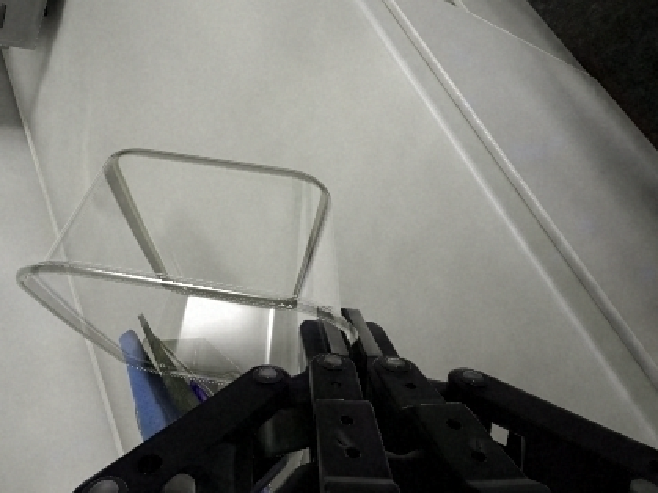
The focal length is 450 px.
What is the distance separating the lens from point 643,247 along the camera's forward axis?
1.273ft

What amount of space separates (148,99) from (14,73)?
48.9 centimetres

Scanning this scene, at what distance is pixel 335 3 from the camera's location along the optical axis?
0.276 metres

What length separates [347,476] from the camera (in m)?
0.079

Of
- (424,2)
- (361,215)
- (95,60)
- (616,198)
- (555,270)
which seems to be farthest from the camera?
(95,60)

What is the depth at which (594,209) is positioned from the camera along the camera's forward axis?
14.04 inches

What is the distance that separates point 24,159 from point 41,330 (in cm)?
29.5

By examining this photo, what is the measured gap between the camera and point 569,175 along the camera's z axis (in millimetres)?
365

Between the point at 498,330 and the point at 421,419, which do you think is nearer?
the point at 421,419

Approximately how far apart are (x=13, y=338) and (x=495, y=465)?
0.646m

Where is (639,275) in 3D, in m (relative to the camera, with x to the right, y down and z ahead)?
(0.204, 0.018, 0.337)

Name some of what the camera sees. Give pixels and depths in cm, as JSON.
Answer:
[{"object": "clear plastic container", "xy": [264, 245], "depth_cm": 13.1}]

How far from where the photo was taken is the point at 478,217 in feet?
0.790

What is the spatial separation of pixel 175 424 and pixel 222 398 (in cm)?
1.3

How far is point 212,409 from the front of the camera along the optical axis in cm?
10.1

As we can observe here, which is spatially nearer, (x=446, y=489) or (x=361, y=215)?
(x=446, y=489)

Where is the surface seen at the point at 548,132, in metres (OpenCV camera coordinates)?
(0.179, -0.096, 0.400)

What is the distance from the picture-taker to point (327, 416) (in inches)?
3.68
